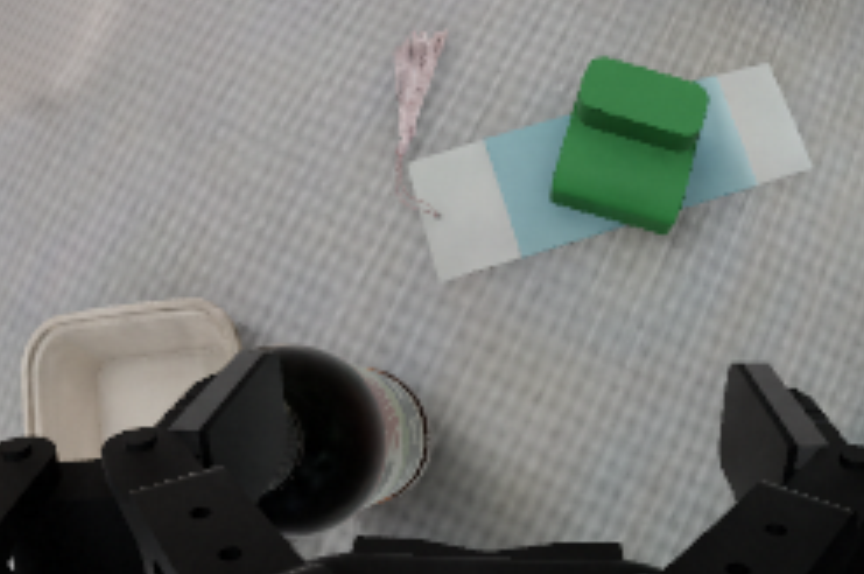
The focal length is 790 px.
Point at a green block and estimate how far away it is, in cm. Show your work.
Location: (641, 148)
Endpoints: (609, 220), (651, 70)
Size in pixels = √((651 - 609)² + (220 - 70)²) = 156 px
Physical size ≈ 7.9 cm
Depth = focal length · physical size / size in pixels = 790 · 7.9 / 156 = 40.0 cm
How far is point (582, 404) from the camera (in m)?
0.389
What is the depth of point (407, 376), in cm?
39.1
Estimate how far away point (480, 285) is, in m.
0.400
